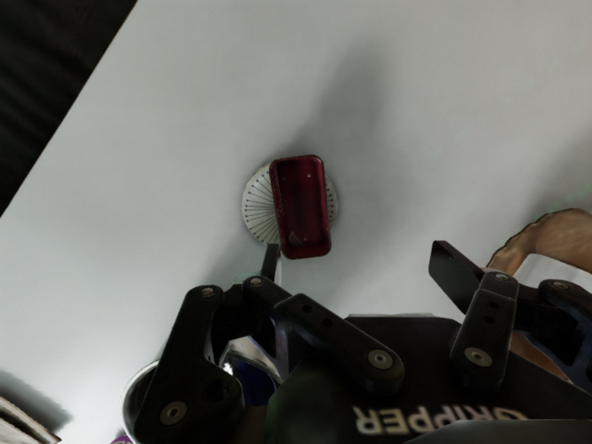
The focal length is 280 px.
camera range to the red trolley @ (304,216) (centimetres) = 27.9
the spot at pixel (115,211) z-depth (centimetres) = 30.8
Euclidean distance the red trolley @ (304,216) to the spot at pixel (542,258) (centimetres) = 27.4
the spot at pixel (5,355) or the spot at pixel (520,235) farther away = spot at pixel (5,355)
foreground pick, the spot at pixel (281,188) vs the spot at pixel (362,242) = spot at pixel (281,188)
the spot at pixel (542,258) depth from viewpoint (centimetres) = 31.5
the spot at pixel (520,235) to the spot at pixel (362,242) straight line (centimetres) = 15.4
